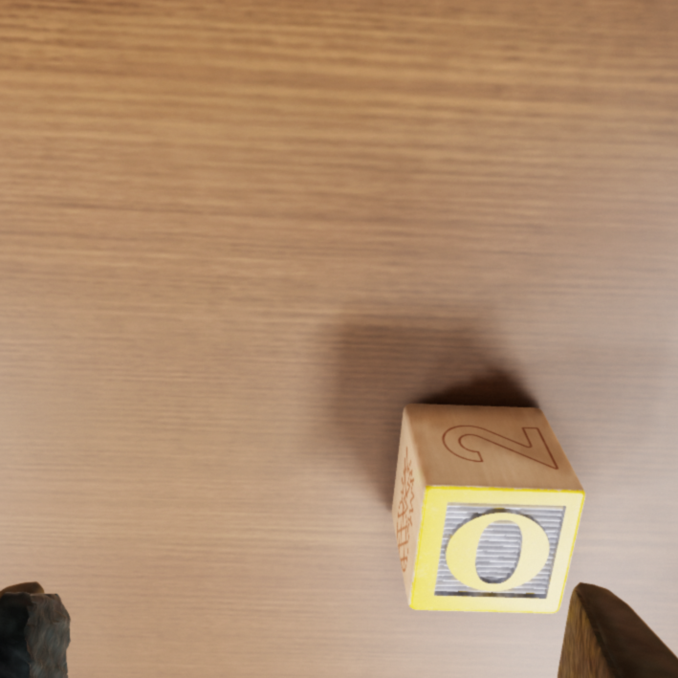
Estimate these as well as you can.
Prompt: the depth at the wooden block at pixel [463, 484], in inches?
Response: 6.3 inches

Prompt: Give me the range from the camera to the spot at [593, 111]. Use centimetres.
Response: 16.2 centimetres

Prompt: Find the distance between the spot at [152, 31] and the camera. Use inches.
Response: 6.0 inches

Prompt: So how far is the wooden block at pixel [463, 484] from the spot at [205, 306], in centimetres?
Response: 6.1 centimetres

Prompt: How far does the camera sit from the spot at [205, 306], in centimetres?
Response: 17.5 centimetres

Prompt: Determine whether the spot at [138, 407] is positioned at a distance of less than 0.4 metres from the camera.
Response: yes

